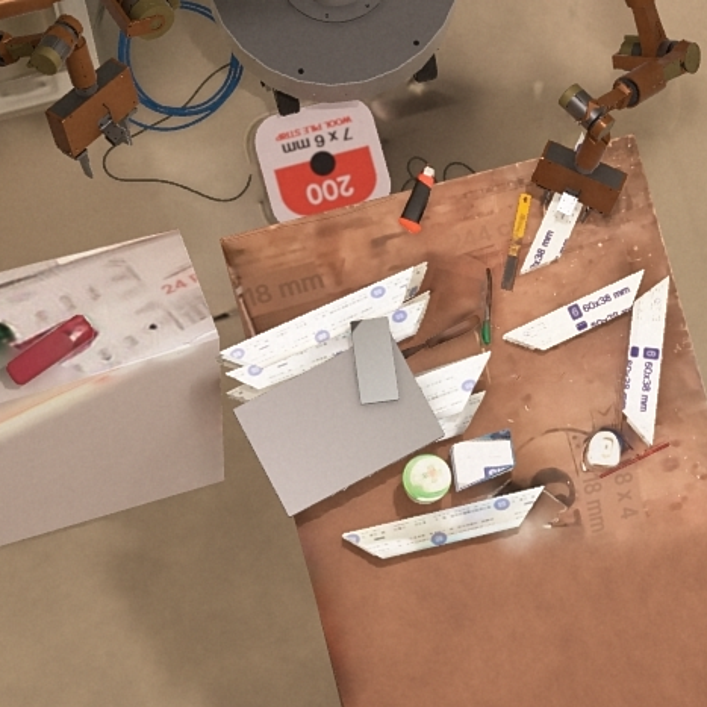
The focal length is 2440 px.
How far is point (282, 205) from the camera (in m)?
5.33
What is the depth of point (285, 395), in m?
4.39
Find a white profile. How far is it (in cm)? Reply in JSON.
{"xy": [597, 305], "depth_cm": 446.9}
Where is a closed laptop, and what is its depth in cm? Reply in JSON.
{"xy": [294, 445], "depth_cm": 438.0}
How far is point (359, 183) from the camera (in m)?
5.33
